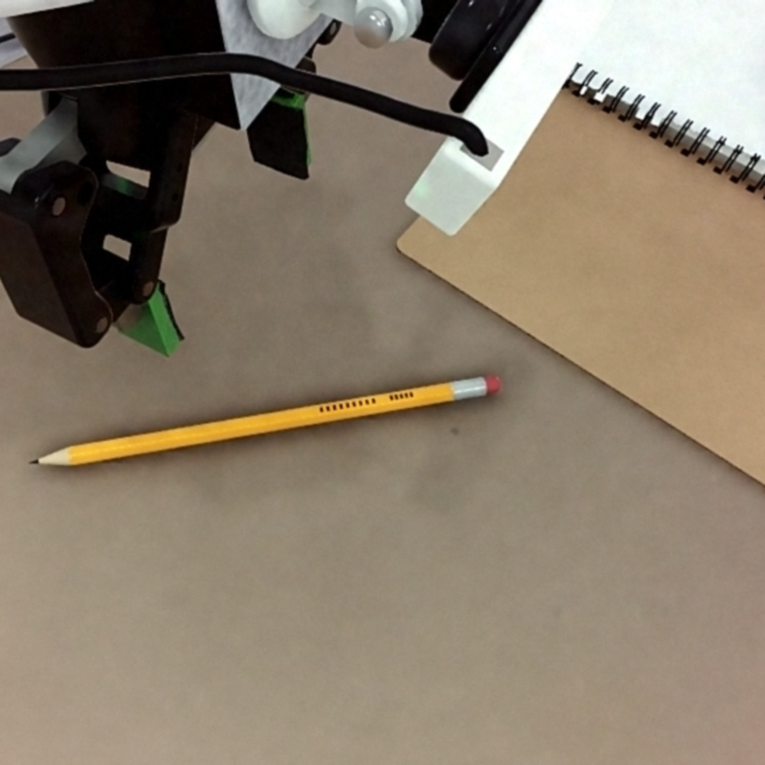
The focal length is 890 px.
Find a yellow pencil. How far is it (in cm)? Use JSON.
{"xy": [182, 436], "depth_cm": 33.8}
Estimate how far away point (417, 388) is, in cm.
35.2
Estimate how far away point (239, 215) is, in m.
0.397
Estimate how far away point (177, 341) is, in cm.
30.5
